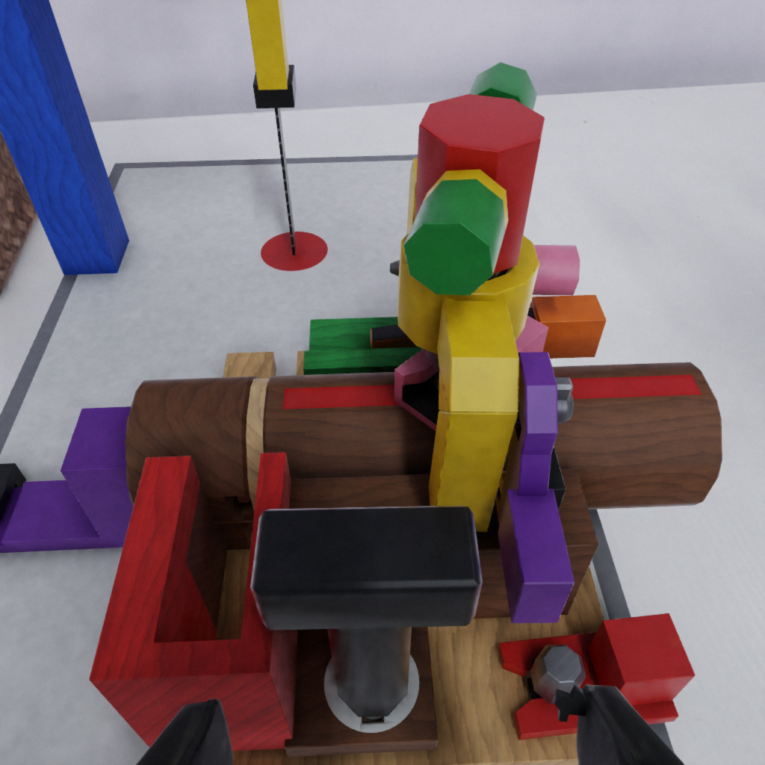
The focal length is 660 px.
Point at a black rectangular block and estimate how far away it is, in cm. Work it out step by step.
Pixel: (332, 586)
Endpoints: (259, 615), (476, 611)
Size in pixels = sqrt((476 - 259)^2 + (615 - 611)^2) = 217 px
Physical size: about 4.1 cm
Depth = focal length * physical size / size in pixels = 660 * 4.1 / 217 = 12.5 cm
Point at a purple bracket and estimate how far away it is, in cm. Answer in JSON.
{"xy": [524, 529], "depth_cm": 13.6}
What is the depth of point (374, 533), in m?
0.125
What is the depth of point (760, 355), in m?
0.392
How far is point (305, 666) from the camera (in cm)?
17.7
